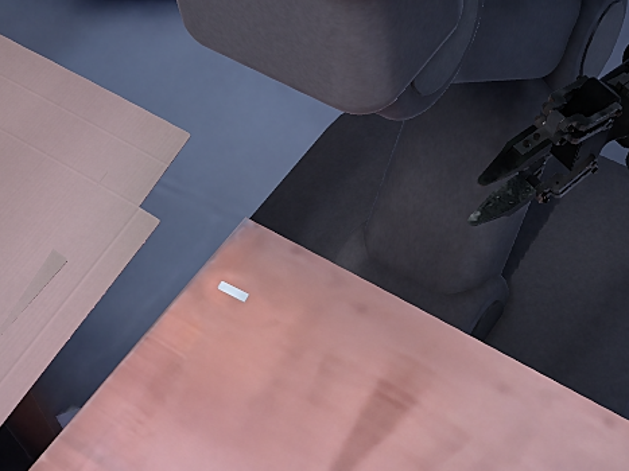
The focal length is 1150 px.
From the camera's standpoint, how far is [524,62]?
3.774ft

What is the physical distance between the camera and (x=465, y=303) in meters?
1.355

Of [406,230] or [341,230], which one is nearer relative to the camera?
[406,230]

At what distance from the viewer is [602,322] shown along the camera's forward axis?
1.421m

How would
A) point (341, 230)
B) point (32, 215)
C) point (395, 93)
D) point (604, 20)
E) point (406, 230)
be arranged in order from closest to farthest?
point (395, 93)
point (32, 215)
point (604, 20)
point (406, 230)
point (341, 230)

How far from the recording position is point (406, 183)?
136.8 cm

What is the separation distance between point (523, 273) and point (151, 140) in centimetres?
62.0

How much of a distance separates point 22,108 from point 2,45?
3.17 inches

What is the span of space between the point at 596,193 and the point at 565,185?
2.207ft

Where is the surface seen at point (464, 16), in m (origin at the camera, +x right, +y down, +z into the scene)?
(0.121, -0.177, 0.924)

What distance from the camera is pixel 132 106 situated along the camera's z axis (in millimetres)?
1044

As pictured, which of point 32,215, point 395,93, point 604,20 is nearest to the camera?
point 395,93

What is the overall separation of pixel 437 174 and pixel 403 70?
496 millimetres

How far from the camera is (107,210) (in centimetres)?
99.2

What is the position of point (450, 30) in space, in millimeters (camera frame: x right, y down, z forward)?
(107, -162, 899)

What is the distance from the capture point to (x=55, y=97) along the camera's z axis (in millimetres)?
1050

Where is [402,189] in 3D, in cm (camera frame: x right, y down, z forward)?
(10.5, -5.6, 137.2)

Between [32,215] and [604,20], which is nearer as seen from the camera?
[32,215]

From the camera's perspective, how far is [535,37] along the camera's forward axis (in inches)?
44.82

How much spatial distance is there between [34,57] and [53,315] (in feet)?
0.893

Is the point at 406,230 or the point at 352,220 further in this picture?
the point at 352,220

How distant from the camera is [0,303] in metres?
0.950

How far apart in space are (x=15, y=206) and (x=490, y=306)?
0.622m
